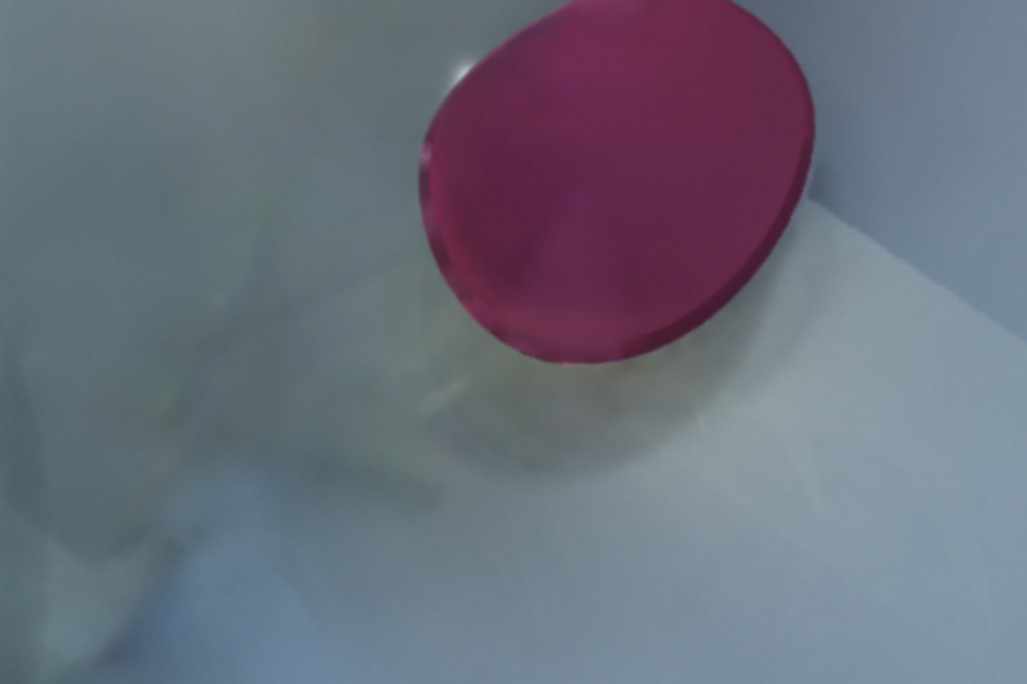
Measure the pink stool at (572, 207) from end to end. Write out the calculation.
Physical span ≈ 23.8 cm
Edge pixels: (460, 301), (778, 36)
Apparent span = √((778 − 460)² + (301 − 36)²) = 414 px
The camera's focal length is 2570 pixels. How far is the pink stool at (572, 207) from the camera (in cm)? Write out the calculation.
Distance from the camera = focal length × physical span ÷ apparent span = 2570 × 23.8 ÷ 414 = 147.7 cm
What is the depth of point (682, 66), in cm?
141.7
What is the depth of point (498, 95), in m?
1.401
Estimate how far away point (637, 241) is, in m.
1.372
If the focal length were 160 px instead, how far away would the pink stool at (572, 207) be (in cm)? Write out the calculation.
Distance from the camera = focal length × physical span ÷ apparent span = 160 × 23.8 ÷ 414 = 9.2 cm
